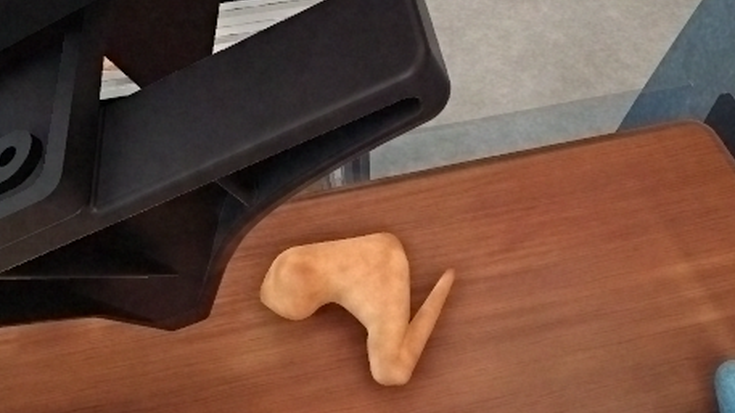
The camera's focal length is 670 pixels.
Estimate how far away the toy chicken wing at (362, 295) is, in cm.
24.7
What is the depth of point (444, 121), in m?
1.187
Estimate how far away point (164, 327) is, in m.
0.171
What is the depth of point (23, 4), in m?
0.092
